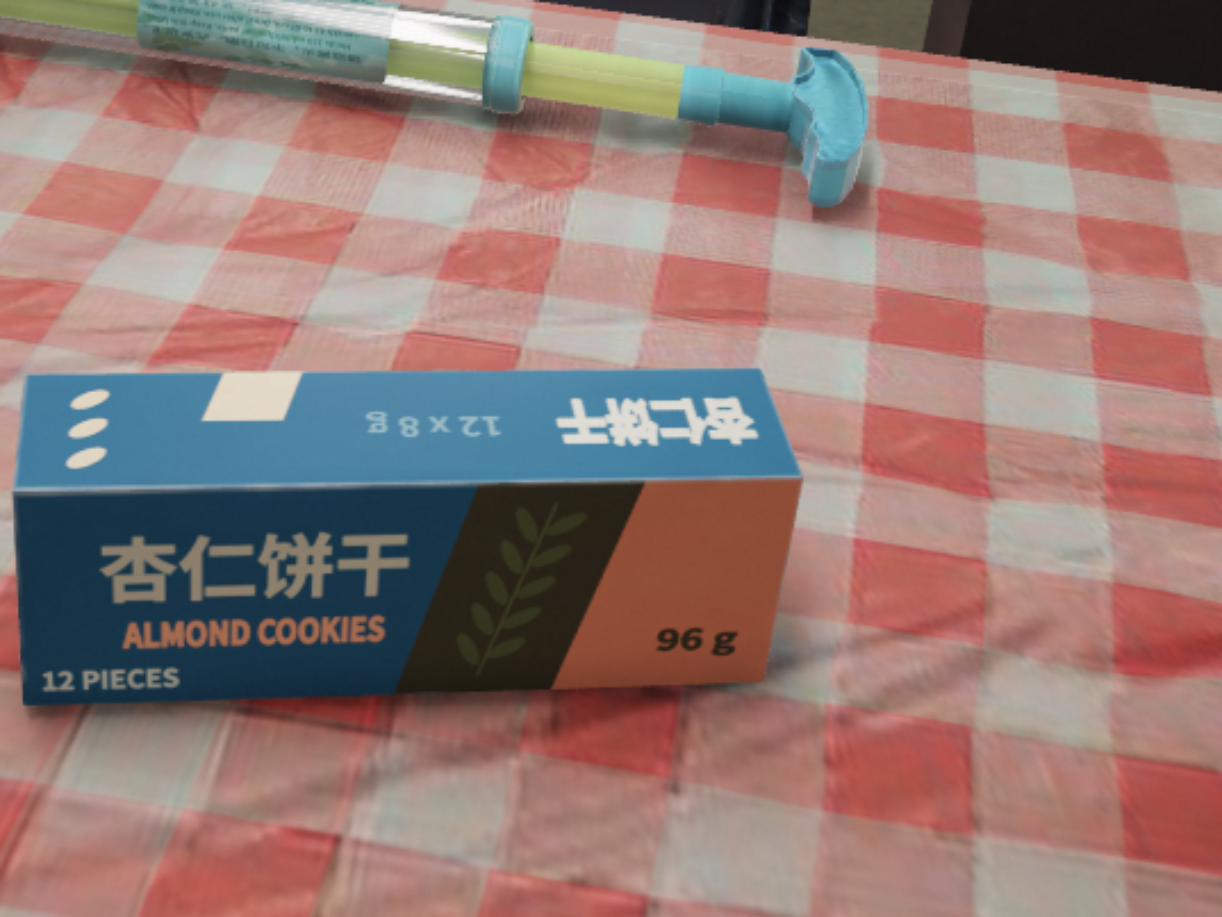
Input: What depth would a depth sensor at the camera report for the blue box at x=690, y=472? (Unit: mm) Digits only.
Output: 438
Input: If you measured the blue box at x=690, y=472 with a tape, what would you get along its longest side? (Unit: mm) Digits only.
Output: 160
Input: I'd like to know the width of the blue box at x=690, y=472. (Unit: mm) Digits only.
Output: 69
